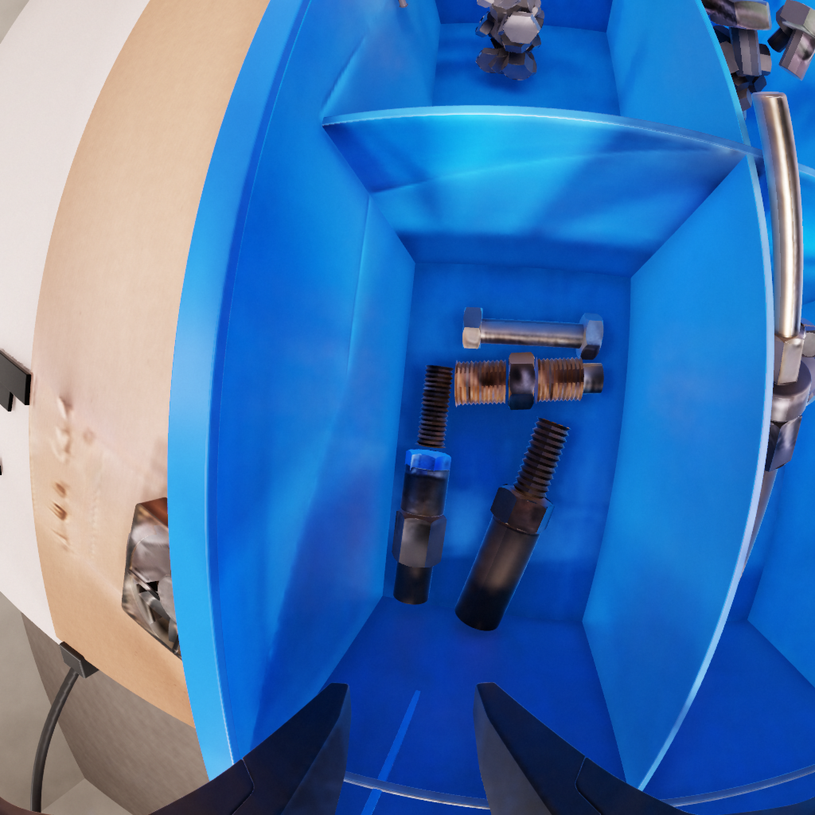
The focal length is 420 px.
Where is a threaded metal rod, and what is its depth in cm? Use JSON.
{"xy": [413, 569], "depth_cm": 17.7}
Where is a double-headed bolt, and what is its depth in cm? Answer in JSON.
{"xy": [567, 333], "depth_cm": 16.6}
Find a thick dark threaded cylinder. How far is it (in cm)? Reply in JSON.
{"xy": [516, 513], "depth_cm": 16.2}
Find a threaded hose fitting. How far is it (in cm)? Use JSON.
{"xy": [522, 380], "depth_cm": 16.5}
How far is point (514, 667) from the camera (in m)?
0.142
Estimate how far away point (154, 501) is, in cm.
22.3
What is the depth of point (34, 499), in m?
0.279
